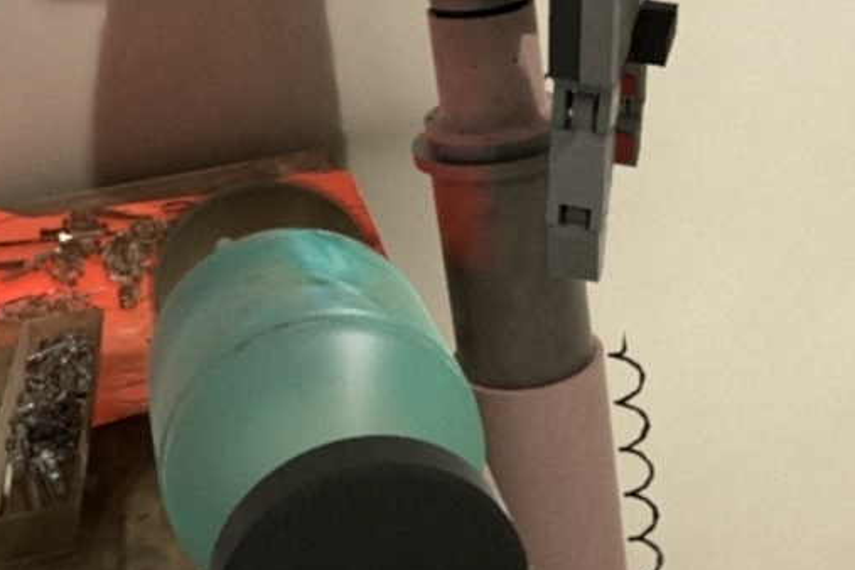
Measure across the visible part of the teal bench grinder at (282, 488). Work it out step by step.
Physical span ≈ 17.7 cm
Edges: (163, 503), (483, 463)
Apparent span = √((483 − 163)² + (503 − 463)²) = 322 px
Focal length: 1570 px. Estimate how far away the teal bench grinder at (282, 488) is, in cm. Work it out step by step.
Depth = focal length × physical span ÷ apparent span = 1570 × 17.7 ÷ 322 = 86.3 cm
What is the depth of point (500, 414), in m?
1.516
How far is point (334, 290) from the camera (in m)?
0.872
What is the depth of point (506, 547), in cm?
74.7
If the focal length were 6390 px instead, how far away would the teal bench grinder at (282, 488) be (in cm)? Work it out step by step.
Depth = focal length × physical span ÷ apparent span = 6390 × 17.7 ÷ 322 = 351.3 cm
